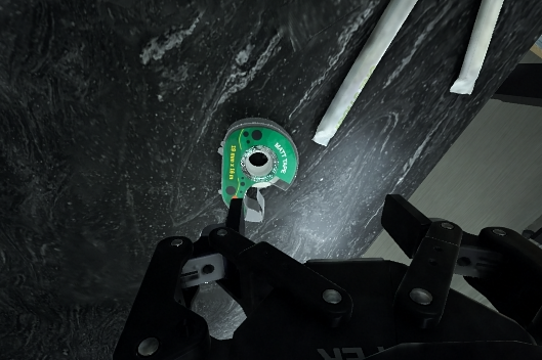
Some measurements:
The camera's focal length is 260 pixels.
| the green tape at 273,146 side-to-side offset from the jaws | 0.8 in to the left |
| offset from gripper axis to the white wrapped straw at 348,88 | 1.7 in to the right, 2.5 in up |
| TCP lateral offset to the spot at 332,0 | 1.0 in to the right |
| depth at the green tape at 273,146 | 9.1 in |
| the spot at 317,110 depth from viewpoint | 9.4 in |
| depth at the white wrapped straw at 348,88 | 8.5 in |
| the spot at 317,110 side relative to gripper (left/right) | right |
